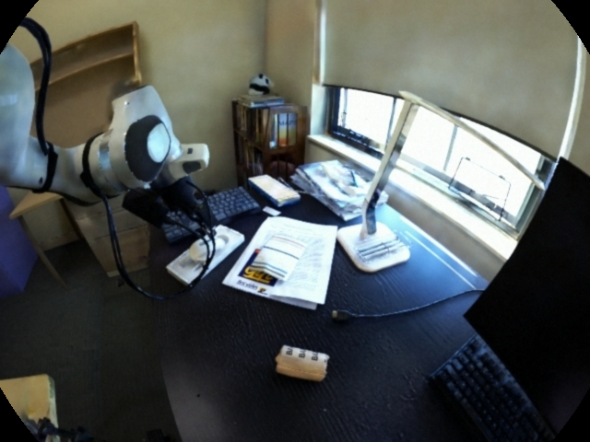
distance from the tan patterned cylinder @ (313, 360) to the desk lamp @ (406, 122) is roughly 48.0 centimetres
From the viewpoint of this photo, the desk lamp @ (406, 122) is 41.9 centimetres away.
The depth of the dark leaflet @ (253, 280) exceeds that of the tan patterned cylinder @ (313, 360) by 19.1 centimetres.
